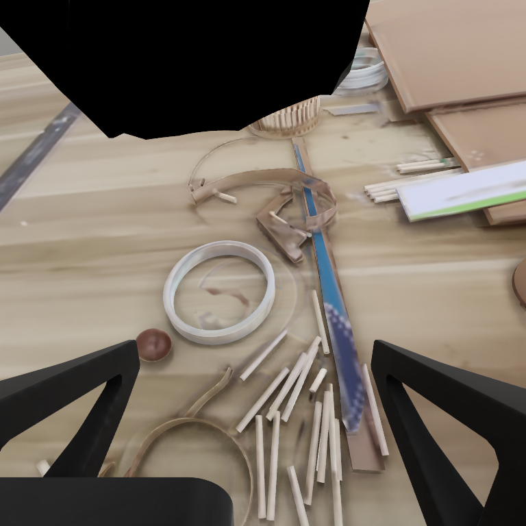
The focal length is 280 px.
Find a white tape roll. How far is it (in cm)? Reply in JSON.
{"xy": [235, 246], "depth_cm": 25.4}
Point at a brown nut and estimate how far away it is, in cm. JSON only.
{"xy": [151, 346], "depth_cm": 19.6}
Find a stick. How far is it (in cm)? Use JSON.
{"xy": [255, 409], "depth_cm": 17.6}
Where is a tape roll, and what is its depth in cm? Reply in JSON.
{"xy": [377, 86], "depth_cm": 41.5}
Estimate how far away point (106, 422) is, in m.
0.10
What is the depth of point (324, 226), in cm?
26.6
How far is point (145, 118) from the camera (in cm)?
1.6
